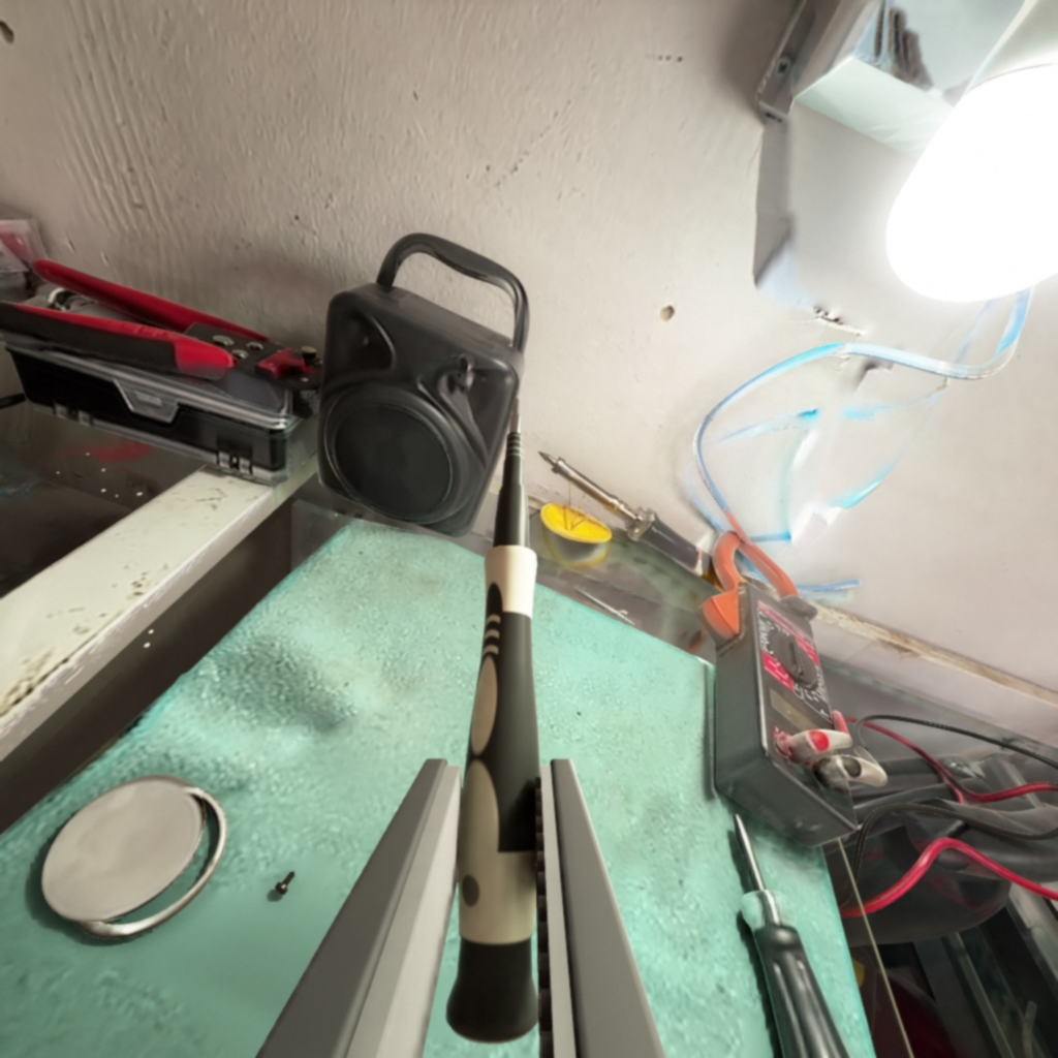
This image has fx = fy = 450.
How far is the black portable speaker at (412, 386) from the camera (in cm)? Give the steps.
Actual size ≈ 16.0 cm
Edges: (376, 513), (454, 242)
Size in pixels = √((454 - 376)² + (513 - 242)²) = 282 px
Depth = focal length × actual size / size in pixels = 450 × 16.0 / 282 = 25.5 cm
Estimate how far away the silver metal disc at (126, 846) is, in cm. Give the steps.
Actual size ≈ 4.7 cm
Edges: (85, 805), (185, 906)
Size in pixels = √((185 - 85)² + (906 - 805)²) = 142 px
Depth = focal length × actual size / size in pixels = 450 × 4.7 / 142 = 14.9 cm
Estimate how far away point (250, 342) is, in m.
0.277
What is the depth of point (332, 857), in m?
0.158
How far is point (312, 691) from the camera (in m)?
0.198
